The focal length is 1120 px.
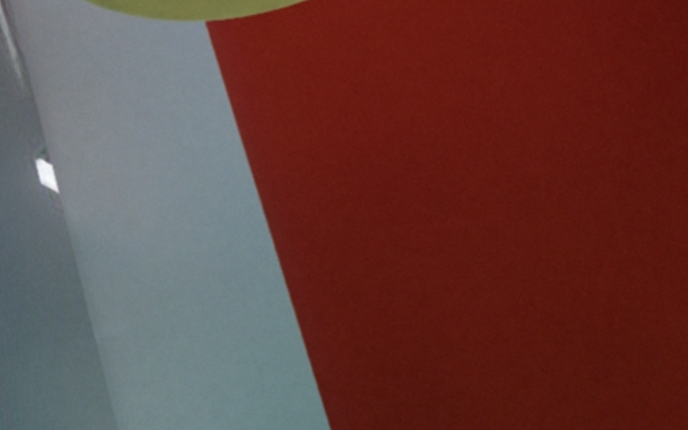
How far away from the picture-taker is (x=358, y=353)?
57.9 cm

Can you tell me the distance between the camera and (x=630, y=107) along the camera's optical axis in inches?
22.56

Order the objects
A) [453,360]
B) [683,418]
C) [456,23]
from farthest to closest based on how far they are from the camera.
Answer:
[456,23]
[453,360]
[683,418]

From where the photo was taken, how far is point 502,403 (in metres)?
0.553

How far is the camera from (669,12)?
580mm

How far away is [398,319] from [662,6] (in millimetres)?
213

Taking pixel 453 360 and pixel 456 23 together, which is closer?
pixel 453 360

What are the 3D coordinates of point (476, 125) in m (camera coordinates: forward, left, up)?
(0.592, -0.070, 0.048)

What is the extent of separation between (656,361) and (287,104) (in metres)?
0.241

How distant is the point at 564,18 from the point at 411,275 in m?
0.159

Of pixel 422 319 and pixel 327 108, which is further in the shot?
pixel 327 108

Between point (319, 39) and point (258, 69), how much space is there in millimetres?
39

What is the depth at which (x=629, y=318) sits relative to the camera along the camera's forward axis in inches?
21.55

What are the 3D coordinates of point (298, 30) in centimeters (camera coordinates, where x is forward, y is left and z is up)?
(63.4, 2.6, 10.5)

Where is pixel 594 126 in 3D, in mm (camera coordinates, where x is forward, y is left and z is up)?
(576, -129, 45)

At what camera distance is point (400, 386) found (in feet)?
1.866

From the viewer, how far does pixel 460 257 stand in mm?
577

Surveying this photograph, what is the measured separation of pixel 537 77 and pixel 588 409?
0.571ft

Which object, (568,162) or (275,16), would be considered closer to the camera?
(568,162)

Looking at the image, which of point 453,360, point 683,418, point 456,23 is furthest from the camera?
point 456,23

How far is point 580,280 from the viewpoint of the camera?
55.8 centimetres

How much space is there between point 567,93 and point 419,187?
3.57 inches

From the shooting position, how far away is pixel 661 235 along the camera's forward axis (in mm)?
553
